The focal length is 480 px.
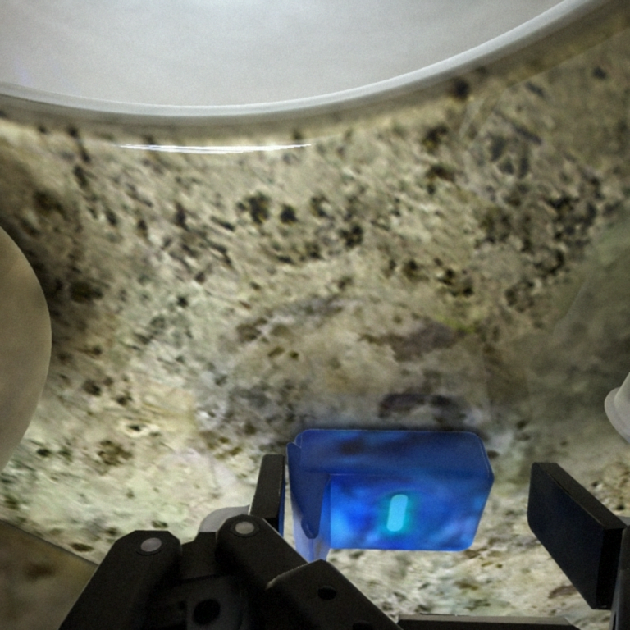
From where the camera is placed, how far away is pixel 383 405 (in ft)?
0.494

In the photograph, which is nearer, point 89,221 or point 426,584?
point 89,221

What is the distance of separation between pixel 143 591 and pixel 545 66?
0.126 meters

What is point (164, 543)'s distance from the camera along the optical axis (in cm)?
9.8

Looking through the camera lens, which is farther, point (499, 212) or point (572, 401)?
point (572, 401)

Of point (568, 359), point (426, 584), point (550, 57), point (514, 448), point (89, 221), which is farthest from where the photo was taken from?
point (426, 584)

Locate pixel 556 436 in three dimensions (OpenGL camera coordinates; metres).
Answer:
(0.078, -0.039, -0.156)

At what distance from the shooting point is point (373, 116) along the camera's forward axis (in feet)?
0.343

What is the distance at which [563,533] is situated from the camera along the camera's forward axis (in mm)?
131

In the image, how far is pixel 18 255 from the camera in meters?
0.111

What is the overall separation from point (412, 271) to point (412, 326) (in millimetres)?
18

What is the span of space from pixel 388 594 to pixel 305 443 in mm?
110

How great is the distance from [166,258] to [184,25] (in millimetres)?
125

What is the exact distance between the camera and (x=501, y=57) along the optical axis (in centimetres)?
9.9

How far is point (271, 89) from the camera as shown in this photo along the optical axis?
0.530 ft

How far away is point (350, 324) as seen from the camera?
134 mm

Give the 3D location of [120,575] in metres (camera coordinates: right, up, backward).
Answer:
(-0.036, -0.048, -0.089)
